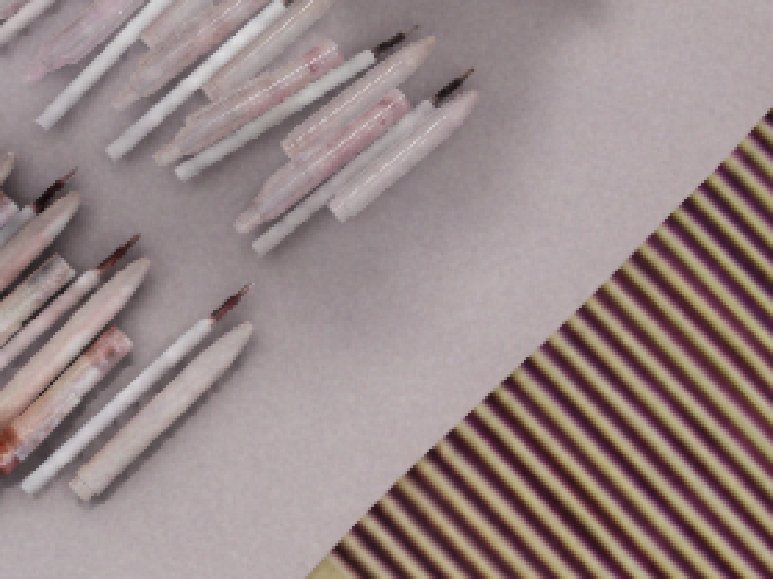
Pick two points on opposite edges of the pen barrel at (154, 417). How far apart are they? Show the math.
True span ≈ 8.6 cm
Endpoints: (78, 492), (251, 324)
Span in the image = sqrt((251 - 78)^2 + (492 - 324)^2) = 241 px
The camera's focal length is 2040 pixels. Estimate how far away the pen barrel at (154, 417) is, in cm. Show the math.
Depth = focal length * true span / span in the image = 2040 * 8.6 / 241 = 72.8 cm
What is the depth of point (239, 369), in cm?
76.6
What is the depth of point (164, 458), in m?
0.756
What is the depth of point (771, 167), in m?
0.805
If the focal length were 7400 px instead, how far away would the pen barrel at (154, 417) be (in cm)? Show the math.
Depth = focal length * true span / span in the image = 7400 * 8.6 / 241 = 264.1 cm
